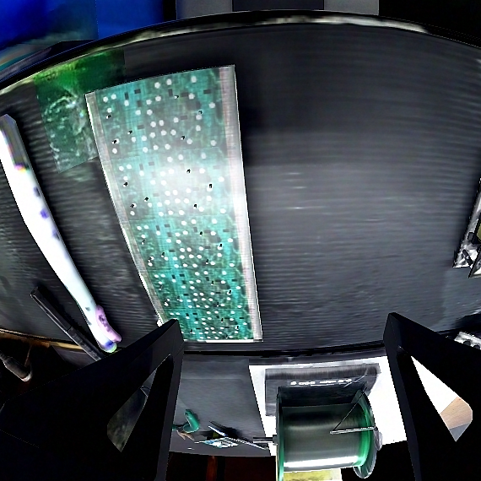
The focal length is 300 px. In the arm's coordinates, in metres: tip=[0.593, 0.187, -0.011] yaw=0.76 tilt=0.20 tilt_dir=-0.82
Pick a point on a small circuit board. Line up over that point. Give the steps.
Small circuit board: pixel (219, 440)
Going straight down, the gripper lands at: (279, 232)
Offset right in the image ≈ -0.092 m
Offset up in the image ≈ -0.346 m
Image right, in the arm's axes = (cos(yaw), sin(yaw)) = (cos(0.76), sin(0.76)) = (0.725, 0.689)
Image up, in the arm's axes = (-sin(yaw), cos(yaw)) = (-0.689, 0.725)
Move = offset right × image right + offset up × image up = -0.092 × (0.725, 0.689) + (-0.346) × (-0.689, 0.725) = (0.172, -0.314) m
Goal = tip + move = (0.593, 0.187) + (0.172, -0.314) = (0.765, -0.127) m
Length of the move = √(0.172² + (-0.314)²) = 0.358 m
Lined up to begin with (within 0.02 m)? 0.358 ≥ 0.02, so no
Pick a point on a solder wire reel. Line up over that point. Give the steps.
Solder wire reel: pixel (327, 421)
Going straight down, the gripper lands at: (279, 232)
Offset right in the image ≈ 0.039 m
Offset up in the image ≈ -0.167 m
Image right, in the arm's axes = (cos(yaw), sin(yaw)) = (cos(0.76), sin(0.76)) = (0.725, 0.689)
Image up, in the arm's axes = (-sin(yaw), cos(yaw)) = (-0.689, 0.725)
Move = offset right × image right + offset up × image up = 0.039 × (0.725, 0.689) + (-0.167) × (-0.689, 0.725) = (0.143, -0.094) m
Goal = tip + move = (0.593, 0.187) + (0.143, -0.094) = (0.736, 0.093) m
Length of the move = √(0.143² + (-0.094)²) = 0.171 m
Lined up to begin with (within 0.02 m)? 0.171 ≥ 0.02, so no
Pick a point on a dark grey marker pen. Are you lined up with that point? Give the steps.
Dark grey marker pen: pixel (75, 336)
Going straight down, the gripper lands at: (279, 232)
Offset right in the image ≈ -0.186 m
Offset up in the image ≈ -0.097 m
Image right, in the arm's axes = (cos(yaw), sin(yaw)) = (cos(0.76), sin(0.76)) = (0.725, 0.689)
Image up, in the arm's axes = (-sin(yaw), cos(yaw)) = (-0.689, 0.725)
Move = offset right × image right + offset up × image up = -0.186 × (0.725, 0.689) + (-0.097) × (-0.689, 0.725) = (-0.068, -0.198) m
Goal = tip + move = (0.593, 0.187) + (-0.068, -0.198) = (0.525, -0.011) m
Length of the move = √((-0.068)² + (-0.198)²) = 0.209 m
Lined up (within 0.02 m)? 0.209 ≥ 0.02, so no
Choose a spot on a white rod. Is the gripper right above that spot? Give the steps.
White rod: pixel (27, 185)
Going straight down, the gripper lands at: (279, 232)
Offset right in the image ≈ -0.146 m
Offset up in the image ≈ 0.050 m
Image right, in the arm's axes = (cos(yaw), sin(yaw)) = (cos(0.76), sin(0.76)) = (0.725, 0.689)
Image up, in the arm's axes = (-sin(yaw), cos(yaw)) = (-0.689, 0.725)
Move = offset right × image right + offset up × image up = -0.146 × (0.725, 0.689) + 0.050 × (-0.689, 0.725) = (-0.140, -0.064) m
Goal = tip + move = (0.593, 0.187) + (-0.140, -0.064) = (0.453, 0.123) m
Length of the move = √((-0.140)² + (-0.064)²) = 0.154 m
Lined up (within 0.02 m)? 0.154 ≥ 0.02, so no
